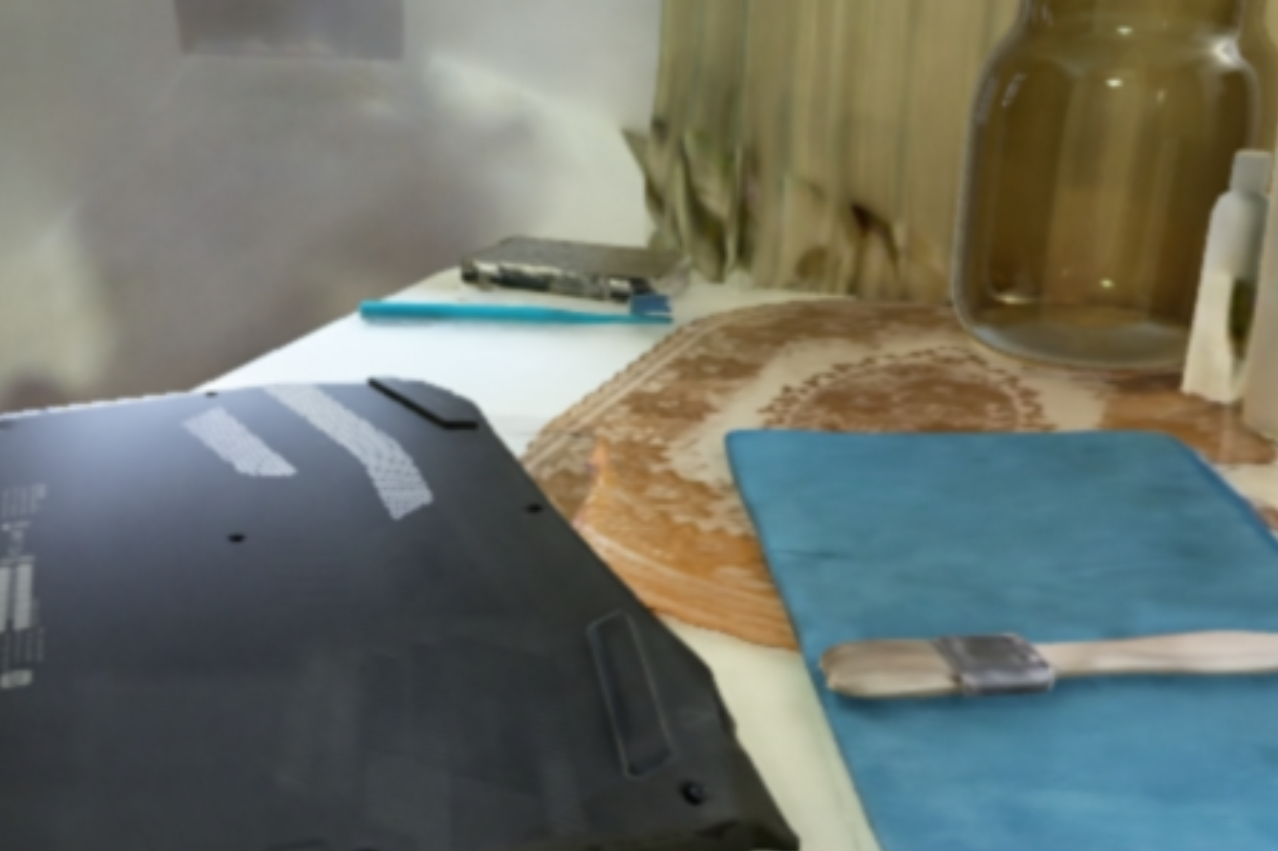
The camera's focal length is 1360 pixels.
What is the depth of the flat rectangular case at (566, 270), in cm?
85.7
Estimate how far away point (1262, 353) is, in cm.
59.9
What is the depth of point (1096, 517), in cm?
51.2
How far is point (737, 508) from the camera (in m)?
0.539
